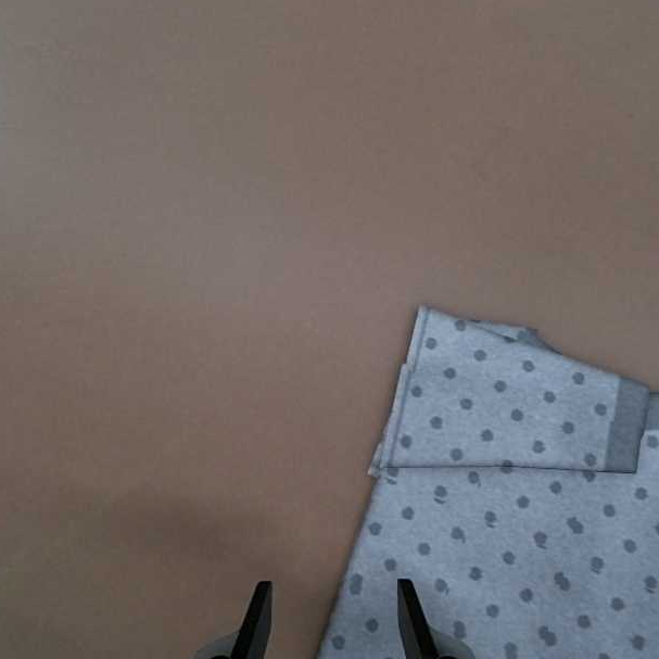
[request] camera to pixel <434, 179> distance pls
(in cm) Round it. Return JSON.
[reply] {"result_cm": 24}
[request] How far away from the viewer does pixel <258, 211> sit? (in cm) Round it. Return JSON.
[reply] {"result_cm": 24}
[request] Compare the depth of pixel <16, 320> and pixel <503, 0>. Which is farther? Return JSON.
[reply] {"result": "pixel <503, 0>"}
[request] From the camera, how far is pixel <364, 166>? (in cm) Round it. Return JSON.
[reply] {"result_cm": 25}
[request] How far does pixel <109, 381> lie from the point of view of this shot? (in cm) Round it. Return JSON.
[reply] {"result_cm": 22}
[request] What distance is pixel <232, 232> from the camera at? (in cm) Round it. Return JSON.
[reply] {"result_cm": 24}
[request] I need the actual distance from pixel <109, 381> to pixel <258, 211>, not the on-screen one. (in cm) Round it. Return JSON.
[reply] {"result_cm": 18}
